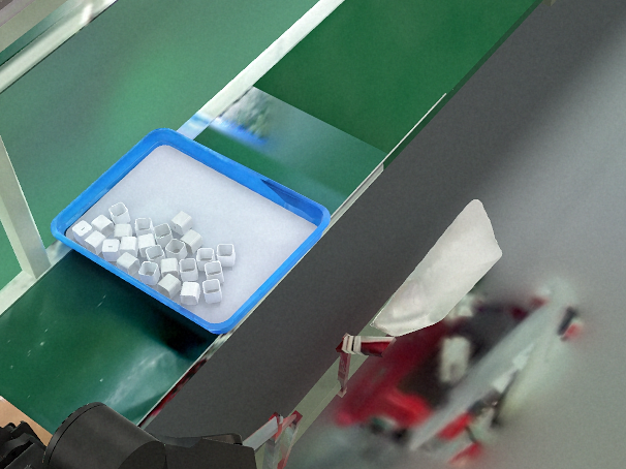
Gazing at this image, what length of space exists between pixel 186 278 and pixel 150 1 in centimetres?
80.1

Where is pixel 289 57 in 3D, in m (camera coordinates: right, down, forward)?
(-0.049, -0.371, 2.374)

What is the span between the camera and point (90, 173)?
221.0 centimetres

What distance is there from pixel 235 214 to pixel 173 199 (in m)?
0.126

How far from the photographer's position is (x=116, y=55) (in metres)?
2.420

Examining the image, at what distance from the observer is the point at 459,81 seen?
229.5cm

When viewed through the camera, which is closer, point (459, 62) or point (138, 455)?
point (138, 455)

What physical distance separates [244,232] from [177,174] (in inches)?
7.96

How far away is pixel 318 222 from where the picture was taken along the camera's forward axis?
2067mm

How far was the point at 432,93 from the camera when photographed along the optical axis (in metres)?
2.279

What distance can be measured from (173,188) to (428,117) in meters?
0.524

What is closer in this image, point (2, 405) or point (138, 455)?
point (138, 455)

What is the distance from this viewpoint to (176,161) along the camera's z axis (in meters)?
2.198

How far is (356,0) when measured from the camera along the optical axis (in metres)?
2.474

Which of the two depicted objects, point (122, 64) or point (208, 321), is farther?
point (122, 64)

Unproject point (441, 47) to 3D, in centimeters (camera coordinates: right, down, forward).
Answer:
(26.8, -39.1, 236.2)

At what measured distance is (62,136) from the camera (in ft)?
7.471
